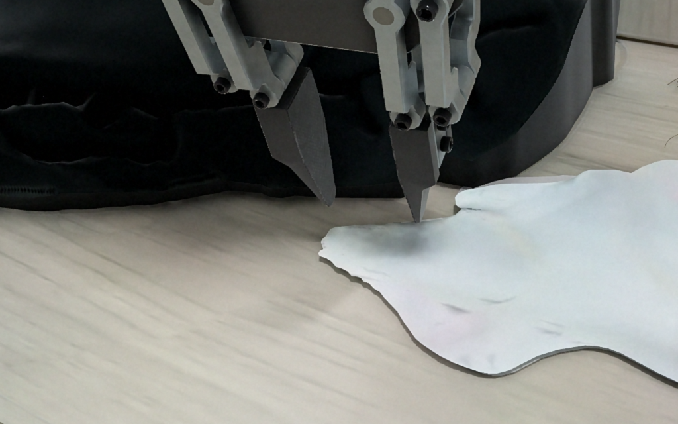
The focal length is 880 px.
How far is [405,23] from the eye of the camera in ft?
0.757

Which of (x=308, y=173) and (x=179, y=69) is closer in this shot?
(x=308, y=173)

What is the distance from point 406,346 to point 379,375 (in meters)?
0.017

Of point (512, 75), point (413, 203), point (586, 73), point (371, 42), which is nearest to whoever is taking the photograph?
point (371, 42)

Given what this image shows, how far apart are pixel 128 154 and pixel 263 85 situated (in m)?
0.128

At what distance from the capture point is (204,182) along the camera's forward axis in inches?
15.22

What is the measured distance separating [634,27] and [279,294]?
0.359 m

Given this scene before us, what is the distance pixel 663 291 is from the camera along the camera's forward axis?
1.011ft

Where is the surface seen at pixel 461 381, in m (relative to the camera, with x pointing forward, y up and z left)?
(0.280, -0.054, -0.039)

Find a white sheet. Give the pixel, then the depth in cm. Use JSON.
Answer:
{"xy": [588, 281], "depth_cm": 31.6}

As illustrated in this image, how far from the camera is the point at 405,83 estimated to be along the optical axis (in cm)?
24.4

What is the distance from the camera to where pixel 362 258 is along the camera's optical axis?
0.337 meters

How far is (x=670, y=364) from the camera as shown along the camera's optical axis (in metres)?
0.276

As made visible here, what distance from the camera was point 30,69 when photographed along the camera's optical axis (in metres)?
0.392

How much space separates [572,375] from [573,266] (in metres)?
0.056

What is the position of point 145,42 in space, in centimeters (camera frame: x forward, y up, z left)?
(40.3, 7.8, 8.8)

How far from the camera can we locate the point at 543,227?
0.353m

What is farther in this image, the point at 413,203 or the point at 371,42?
the point at 413,203
